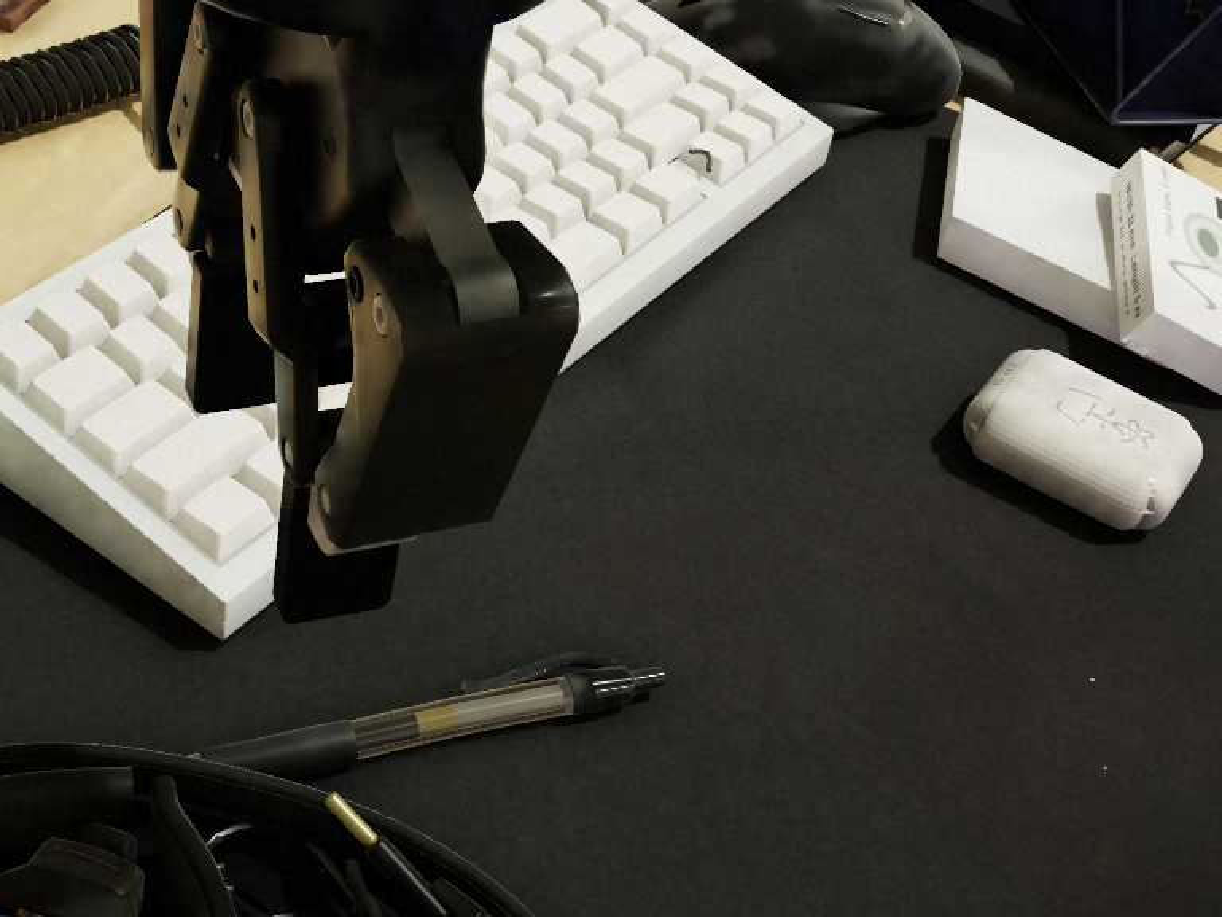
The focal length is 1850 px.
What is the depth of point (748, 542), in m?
0.54
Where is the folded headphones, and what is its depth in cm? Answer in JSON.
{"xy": [38, 814], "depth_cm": 40.4}
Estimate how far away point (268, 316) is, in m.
0.29
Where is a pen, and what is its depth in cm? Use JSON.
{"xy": [411, 728], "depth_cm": 46.0}
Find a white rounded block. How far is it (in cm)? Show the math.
Pixel: (1087, 414)
Endpoints: (982, 388), (1183, 489)
Size in pixels = sqrt((1183 - 982)**2 + (489 - 388)**2) = 225 px
Actual size ~ 6.4 cm
Depth = focal length * actual size / size in pixels = 1850 * 6.4 / 225 = 52.6 cm
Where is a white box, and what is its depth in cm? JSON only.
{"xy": [1030, 241], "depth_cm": 62.7}
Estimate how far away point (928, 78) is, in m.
0.69
